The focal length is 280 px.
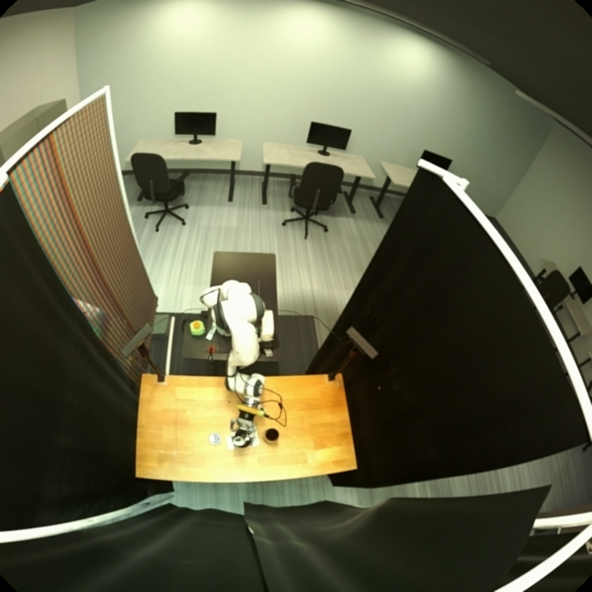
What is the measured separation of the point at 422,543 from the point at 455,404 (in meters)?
0.48

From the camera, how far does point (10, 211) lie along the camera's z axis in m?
0.50

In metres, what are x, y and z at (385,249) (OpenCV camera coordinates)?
(0.398, -0.208, 1.195)

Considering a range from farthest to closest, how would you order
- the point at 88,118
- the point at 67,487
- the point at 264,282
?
the point at 264,282 > the point at 88,118 > the point at 67,487

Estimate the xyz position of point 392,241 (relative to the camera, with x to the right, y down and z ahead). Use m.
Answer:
(0.415, -0.234, 1.138)

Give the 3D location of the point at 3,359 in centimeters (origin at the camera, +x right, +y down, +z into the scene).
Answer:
(-75.3, 16.4, 42.2)

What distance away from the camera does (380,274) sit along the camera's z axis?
50.01 inches

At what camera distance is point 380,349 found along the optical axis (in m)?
1.30

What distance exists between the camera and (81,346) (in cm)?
96.6

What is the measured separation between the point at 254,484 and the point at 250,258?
179.8 centimetres

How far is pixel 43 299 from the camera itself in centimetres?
69.3

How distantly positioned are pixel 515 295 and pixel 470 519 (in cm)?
55.3

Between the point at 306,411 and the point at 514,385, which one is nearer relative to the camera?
the point at 514,385

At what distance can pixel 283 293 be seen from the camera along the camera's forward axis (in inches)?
119.61

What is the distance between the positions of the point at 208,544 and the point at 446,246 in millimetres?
1430

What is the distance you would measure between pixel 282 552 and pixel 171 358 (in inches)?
83.84

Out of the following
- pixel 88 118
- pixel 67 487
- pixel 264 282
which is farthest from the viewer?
pixel 264 282

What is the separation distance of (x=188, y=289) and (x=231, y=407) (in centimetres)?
175.1

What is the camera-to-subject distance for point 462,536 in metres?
0.34

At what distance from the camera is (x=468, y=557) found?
0.892 ft

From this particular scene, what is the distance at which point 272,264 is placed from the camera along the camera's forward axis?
6.946 ft

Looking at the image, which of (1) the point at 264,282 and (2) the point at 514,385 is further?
(1) the point at 264,282

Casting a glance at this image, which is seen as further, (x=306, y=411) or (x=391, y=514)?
(x=306, y=411)
